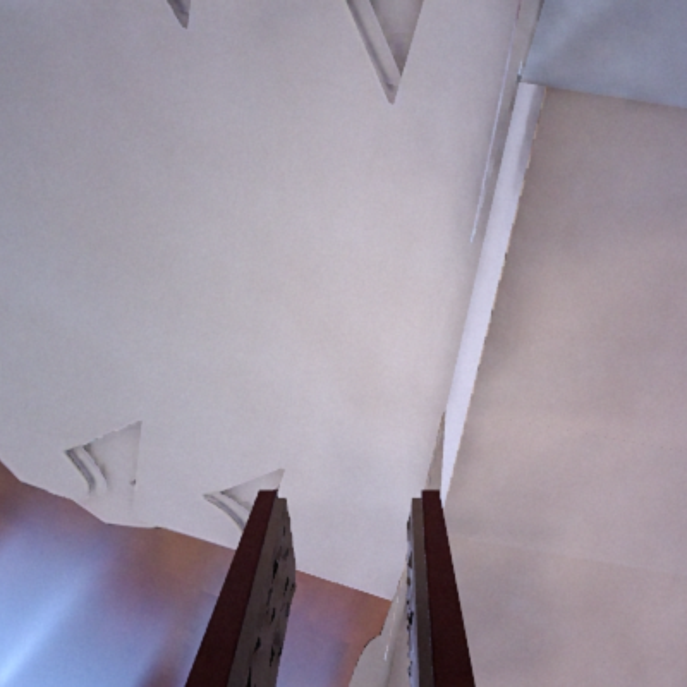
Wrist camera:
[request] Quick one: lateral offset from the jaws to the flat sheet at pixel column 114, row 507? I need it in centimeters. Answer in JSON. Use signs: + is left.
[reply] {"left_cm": 13.4}
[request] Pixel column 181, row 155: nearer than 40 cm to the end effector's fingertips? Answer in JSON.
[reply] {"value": true}
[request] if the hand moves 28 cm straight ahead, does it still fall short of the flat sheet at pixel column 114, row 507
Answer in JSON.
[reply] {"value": false}
